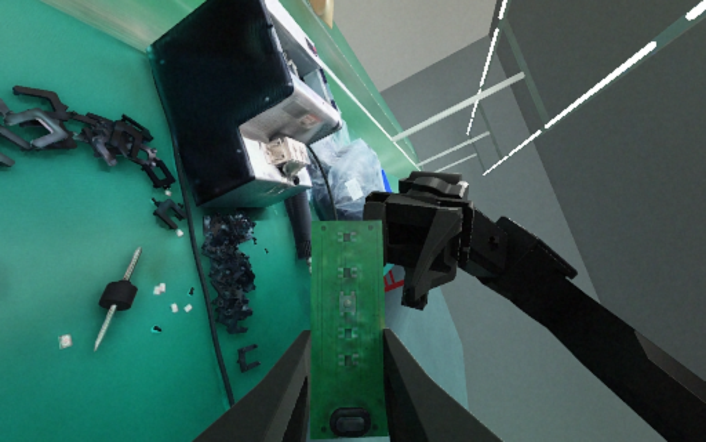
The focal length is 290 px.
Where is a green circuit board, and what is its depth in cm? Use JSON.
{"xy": [360, 319], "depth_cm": 10.4}
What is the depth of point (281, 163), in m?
0.315
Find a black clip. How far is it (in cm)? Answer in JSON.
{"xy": [134, 151], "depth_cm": 24.0}
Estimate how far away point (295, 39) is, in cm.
31.3
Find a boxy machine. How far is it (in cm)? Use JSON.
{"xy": [218, 58], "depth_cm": 28.0}
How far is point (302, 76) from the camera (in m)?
0.380
